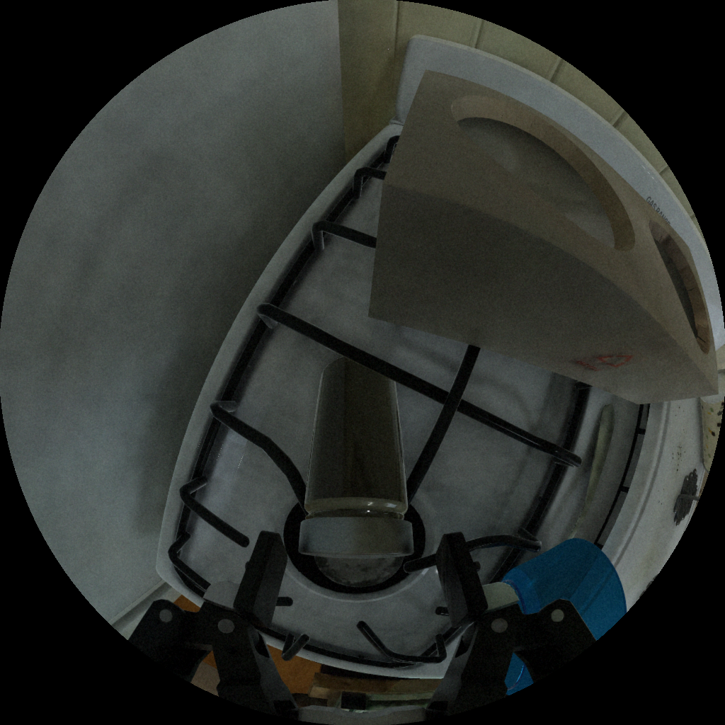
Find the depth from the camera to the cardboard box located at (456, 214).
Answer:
0.04 m
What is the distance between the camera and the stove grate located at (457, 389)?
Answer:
0.11 m
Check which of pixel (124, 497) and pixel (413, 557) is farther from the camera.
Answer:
pixel (413, 557)
